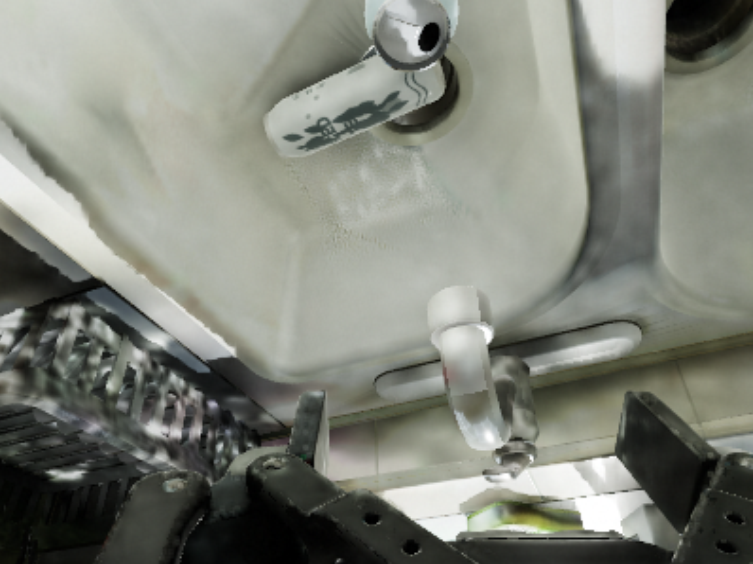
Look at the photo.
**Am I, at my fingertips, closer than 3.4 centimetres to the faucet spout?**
No

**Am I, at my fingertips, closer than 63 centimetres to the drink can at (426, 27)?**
Yes

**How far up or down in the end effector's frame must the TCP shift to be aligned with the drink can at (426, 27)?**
Up by 14.9 centimetres

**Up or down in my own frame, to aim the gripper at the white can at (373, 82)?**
Up

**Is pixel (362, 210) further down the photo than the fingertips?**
No

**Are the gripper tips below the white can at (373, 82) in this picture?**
Yes

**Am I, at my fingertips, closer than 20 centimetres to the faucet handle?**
No

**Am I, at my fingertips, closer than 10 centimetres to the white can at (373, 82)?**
No

